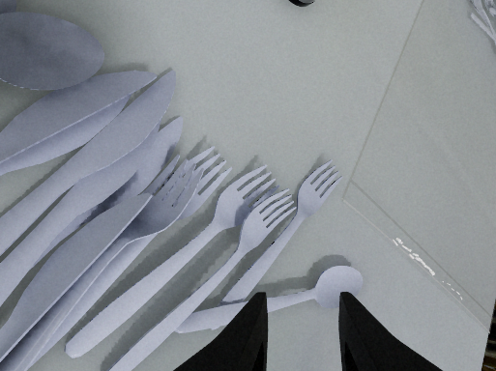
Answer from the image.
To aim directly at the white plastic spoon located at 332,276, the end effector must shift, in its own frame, down.
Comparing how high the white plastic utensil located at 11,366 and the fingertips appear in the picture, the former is lower.
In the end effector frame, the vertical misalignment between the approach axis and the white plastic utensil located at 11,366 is 4.6 cm down.
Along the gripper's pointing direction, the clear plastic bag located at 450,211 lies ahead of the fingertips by 26.9 cm.
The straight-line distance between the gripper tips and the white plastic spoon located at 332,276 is 16.9 cm.
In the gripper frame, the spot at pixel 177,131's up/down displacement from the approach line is 2.5 cm up.
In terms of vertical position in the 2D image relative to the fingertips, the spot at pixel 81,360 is further down.
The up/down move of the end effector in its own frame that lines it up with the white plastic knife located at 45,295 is 2.4 cm down.
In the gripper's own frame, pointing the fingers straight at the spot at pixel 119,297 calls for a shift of 8.9 cm to the left and 4.0 cm down.
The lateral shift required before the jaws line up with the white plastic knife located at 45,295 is 10.9 cm to the left.
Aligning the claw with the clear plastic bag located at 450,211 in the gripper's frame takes 16.4 cm to the right and 10.2 cm down.
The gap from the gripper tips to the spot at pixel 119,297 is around 11.3 cm.
